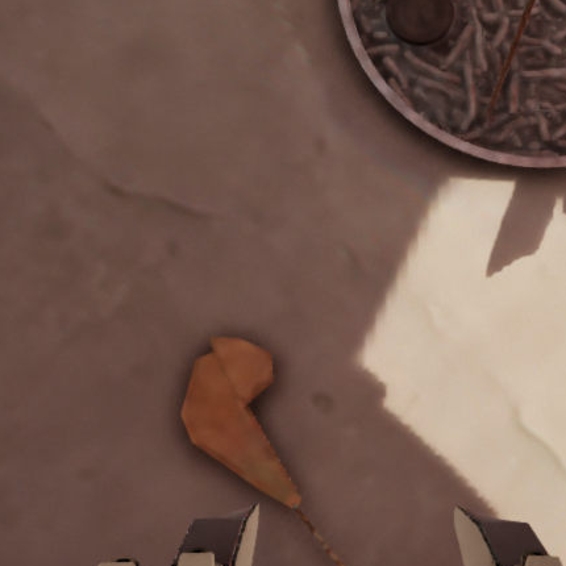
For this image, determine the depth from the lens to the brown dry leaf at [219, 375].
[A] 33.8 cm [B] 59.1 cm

[A] 33.8 cm

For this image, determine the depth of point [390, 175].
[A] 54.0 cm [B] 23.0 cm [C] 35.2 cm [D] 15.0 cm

[C] 35.2 cm

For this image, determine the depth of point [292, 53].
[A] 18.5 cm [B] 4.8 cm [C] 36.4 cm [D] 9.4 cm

[C] 36.4 cm

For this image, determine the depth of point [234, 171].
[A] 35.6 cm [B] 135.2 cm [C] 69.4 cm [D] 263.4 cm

[A] 35.6 cm

